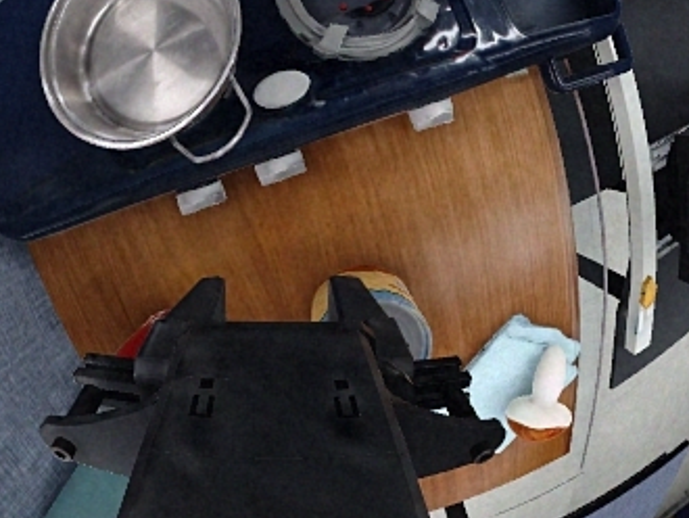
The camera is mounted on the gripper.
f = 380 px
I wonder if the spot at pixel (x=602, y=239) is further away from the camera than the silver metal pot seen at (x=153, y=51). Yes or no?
yes
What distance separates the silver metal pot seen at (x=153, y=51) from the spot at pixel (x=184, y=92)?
3 cm
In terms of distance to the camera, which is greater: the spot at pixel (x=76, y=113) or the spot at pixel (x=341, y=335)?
the spot at pixel (x=76, y=113)
